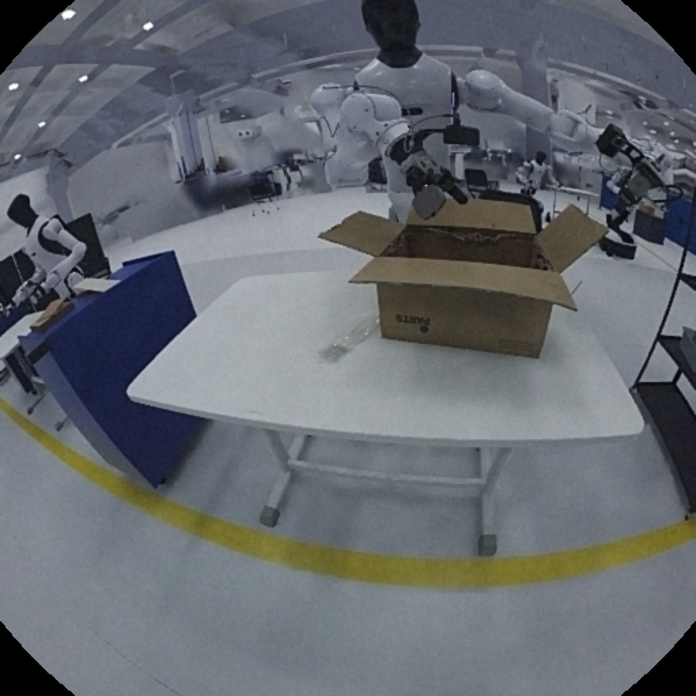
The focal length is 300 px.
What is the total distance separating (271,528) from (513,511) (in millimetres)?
877

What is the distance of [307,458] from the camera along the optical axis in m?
1.20

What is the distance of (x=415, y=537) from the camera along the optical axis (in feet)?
2.86

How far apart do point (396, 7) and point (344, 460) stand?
61.11 inches

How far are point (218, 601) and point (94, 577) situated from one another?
2.042 ft

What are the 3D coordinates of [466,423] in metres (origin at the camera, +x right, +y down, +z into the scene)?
(0.165, 0.104, 0.391)

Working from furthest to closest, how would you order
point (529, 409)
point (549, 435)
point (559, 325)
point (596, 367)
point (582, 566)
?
point (582, 566) > point (559, 325) > point (596, 367) > point (529, 409) > point (549, 435)

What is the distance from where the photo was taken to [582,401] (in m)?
0.37

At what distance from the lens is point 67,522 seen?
2.832 ft

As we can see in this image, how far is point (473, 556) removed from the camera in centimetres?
77.3

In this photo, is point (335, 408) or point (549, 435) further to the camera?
point (335, 408)

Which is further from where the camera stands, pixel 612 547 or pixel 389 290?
pixel 612 547

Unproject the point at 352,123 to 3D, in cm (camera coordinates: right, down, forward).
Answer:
(0.8, -39.8, 43.8)

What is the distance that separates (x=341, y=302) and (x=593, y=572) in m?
1.22

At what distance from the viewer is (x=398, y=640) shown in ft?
1.92

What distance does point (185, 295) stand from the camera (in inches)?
46.19

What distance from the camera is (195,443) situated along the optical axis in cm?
130.4
